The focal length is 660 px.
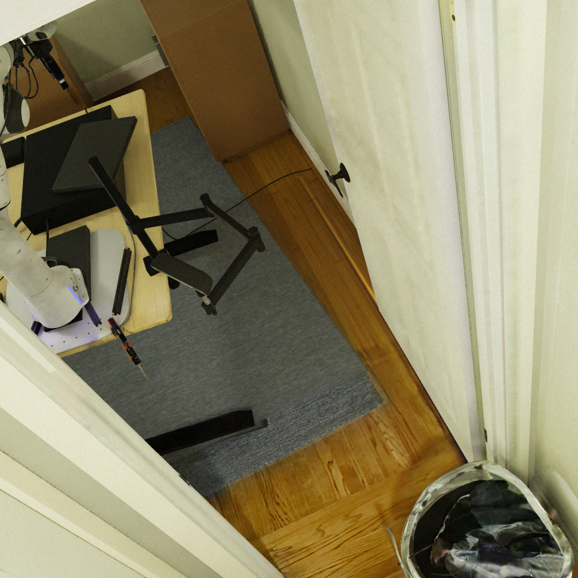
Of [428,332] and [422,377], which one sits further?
[422,377]

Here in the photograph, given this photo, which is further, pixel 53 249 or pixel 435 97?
pixel 53 249

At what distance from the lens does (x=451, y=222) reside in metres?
1.316

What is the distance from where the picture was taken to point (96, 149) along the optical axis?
7.695 feet

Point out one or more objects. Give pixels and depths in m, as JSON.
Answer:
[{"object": "door", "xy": [415, 257], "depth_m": 1.699}]

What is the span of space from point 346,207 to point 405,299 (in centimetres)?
116.4

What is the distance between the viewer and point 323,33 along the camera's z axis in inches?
62.43

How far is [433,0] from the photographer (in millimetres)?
963

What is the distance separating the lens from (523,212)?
3.742ft

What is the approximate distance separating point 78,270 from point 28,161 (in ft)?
2.058

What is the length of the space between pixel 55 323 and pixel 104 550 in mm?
811

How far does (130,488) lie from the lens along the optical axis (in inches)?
52.14

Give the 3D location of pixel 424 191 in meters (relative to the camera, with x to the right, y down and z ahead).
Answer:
(0.274, -0.197, 1.353)

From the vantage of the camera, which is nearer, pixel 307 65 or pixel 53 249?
pixel 53 249

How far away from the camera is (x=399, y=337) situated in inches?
102.64

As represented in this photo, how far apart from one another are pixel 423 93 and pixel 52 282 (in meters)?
1.240

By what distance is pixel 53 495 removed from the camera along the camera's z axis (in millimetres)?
1218

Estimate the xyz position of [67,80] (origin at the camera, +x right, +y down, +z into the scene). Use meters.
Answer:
(-1.307, -1.228, 3.921)
